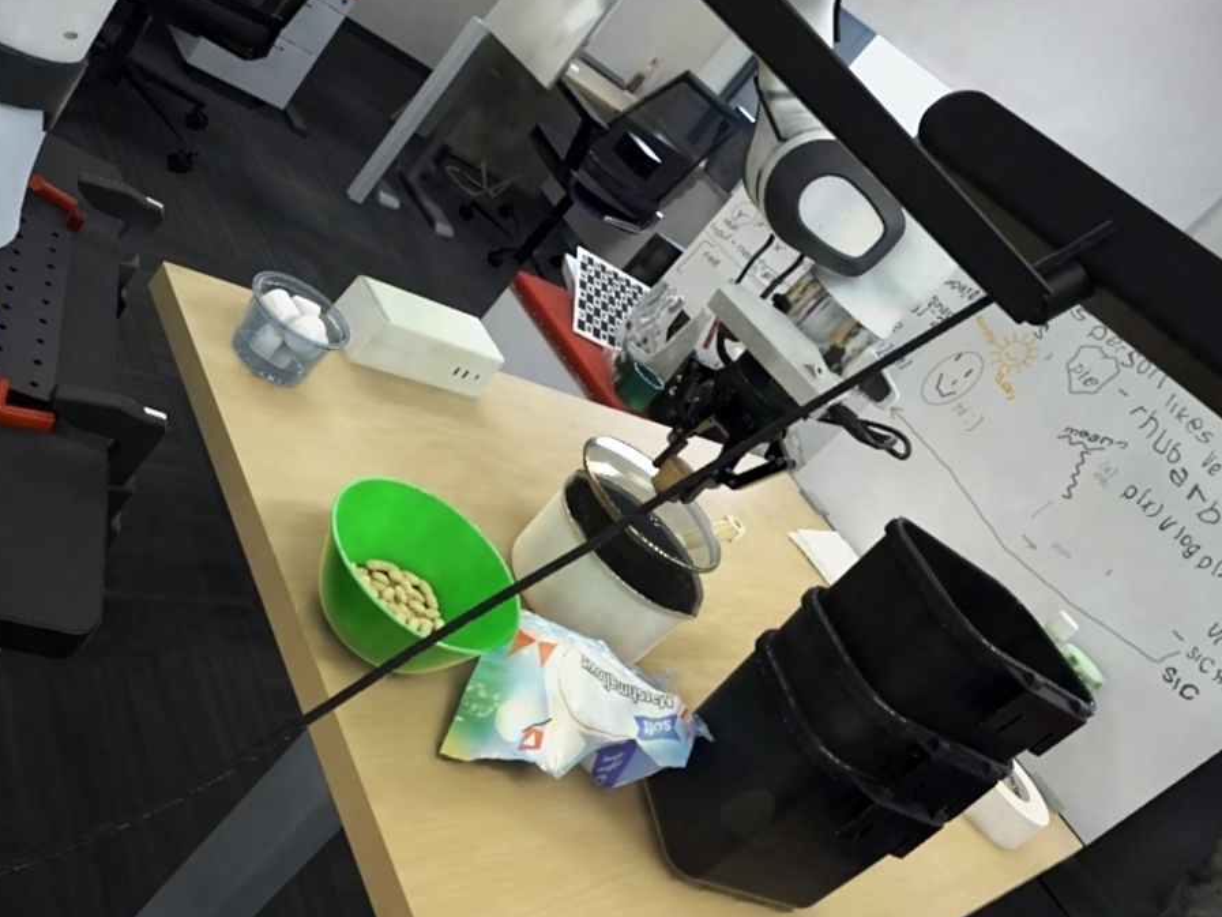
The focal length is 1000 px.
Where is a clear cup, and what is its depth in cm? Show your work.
Pixel: (264, 344)
Edge pixels: (251, 297), (319, 365)
Span in pixels = sqrt((319 - 251)^2 + (365 - 297)^2) = 96 px
Physical span: about 8.0 cm
Depth = focal length * physical span / span in pixels = 1000 * 8.0 / 96 = 83.3 cm
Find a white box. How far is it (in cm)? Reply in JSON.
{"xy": [423, 345], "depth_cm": 102.3}
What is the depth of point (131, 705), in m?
1.48
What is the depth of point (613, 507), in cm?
85.8
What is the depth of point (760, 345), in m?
0.79
